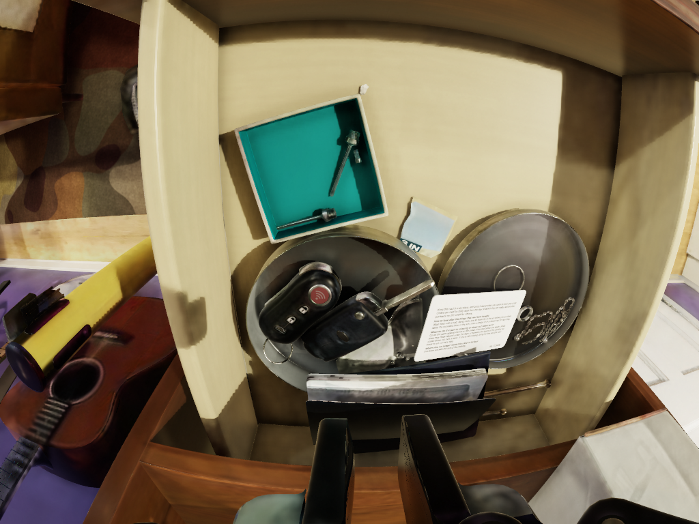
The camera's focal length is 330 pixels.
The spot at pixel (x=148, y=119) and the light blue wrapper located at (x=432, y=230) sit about 6.8 in from each other.
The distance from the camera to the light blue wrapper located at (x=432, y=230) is 8.2 in.
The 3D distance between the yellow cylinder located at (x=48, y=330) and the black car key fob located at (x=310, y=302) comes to 12.4 in.
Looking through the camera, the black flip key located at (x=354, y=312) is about 8.1 in away.
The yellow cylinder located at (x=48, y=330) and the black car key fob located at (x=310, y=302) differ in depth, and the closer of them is the black car key fob.
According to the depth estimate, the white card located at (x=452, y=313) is 8.2 in from the camera.
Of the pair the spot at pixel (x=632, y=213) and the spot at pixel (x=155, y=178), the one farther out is the spot at pixel (x=632, y=213).
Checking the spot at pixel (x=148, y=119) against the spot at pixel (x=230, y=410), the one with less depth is the spot at pixel (x=148, y=119).
